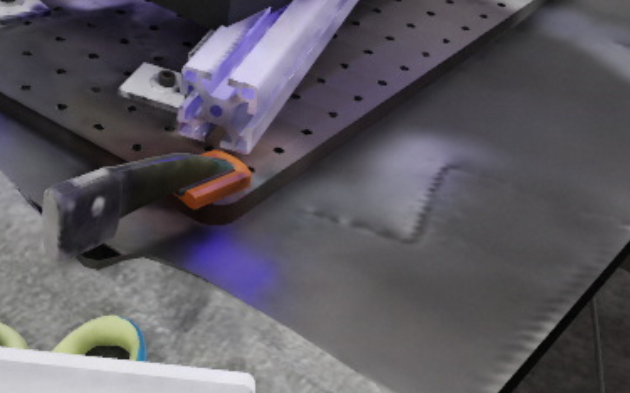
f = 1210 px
Relative to the camera, the spot at [128, 313] sits at a depth of 21 inches.
The camera sees the spot at [32, 168] at a depth of 24 inches.
In camera coordinates, the spot at [291, 234] has a depth of 23 inches.
The spot at [147, 335] lies at roughly 20 inches from the camera.
Of the spot at [430, 241] and the spot at [459, 56], the one farther from the camera is the spot at [459, 56].
